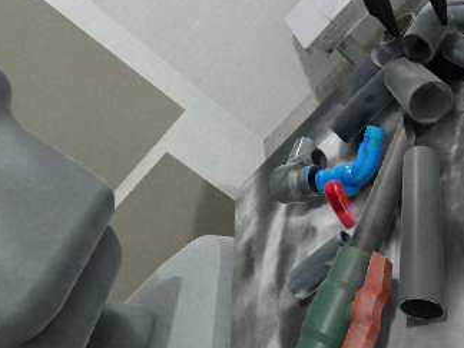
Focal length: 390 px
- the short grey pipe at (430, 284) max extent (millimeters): 125
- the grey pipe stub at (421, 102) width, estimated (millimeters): 38
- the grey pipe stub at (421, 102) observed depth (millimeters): 382
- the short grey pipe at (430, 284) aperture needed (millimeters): 26
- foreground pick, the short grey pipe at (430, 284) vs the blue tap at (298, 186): short grey pipe
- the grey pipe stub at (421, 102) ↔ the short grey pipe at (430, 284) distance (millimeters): 207
